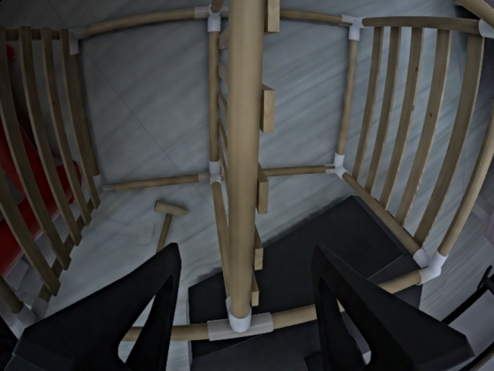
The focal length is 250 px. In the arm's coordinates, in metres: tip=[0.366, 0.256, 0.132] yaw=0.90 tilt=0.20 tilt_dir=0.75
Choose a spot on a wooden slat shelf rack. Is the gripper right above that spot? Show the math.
Wooden slat shelf rack: at (245, 28)
Where the gripper would land: (232, 199)
Error right in the picture: about 0.008 m
Error up in the picture: about 0.093 m
Picture right, in the arm's axes = (cos(yaw), sin(yaw)) = (cos(0.90), sin(0.90)) = (0.622, 0.783)
Picture up, in the arm's axes = (-sin(yaw), cos(yaw)) = (-0.783, 0.622)
Move = error right * picture right + error up * picture up = 0.008 * (0.622, 0.783) + 0.093 * (-0.783, 0.622) = (-0.068, 0.064) m
Goal = tip + move = (0.366, 0.256) + (-0.068, 0.064) = (0.298, 0.320) m
Distance to move = sqrt((-0.068)^2 + 0.064^2) = 0.093 m
Lined up (within 0.02 m)? 0.093 >= 0.02, so no
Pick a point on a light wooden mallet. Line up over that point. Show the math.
Light wooden mallet: at (170, 208)
Where the gripper would land: (232, 199)
Error right in the picture: about -0.095 m
Error up in the picture: about -0.222 m
Picture right, in the arm's axes = (cos(yaw), sin(yaw)) = (cos(0.90), sin(0.90)) = (0.622, 0.783)
Picture up, in the arm's axes = (-sin(yaw), cos(yaw)) = (-0.783, 0.622)
Move = error right * picture right + error up * picture up = -0.095 * (0.622, 0.783) + (-0.222) * (-0.783, 0.622) = (0.115, -0.212) m
Goal = tip + move = (0.366, 0.256) + (0.115, -0.212) = (0.481, 0.044) m
Distance to move = sqrt(0.115^2 + (-0.212)^2) = 0.241 m
Lined up to begin with (within 0.02 m)? 0.241 >= 0.02, so no
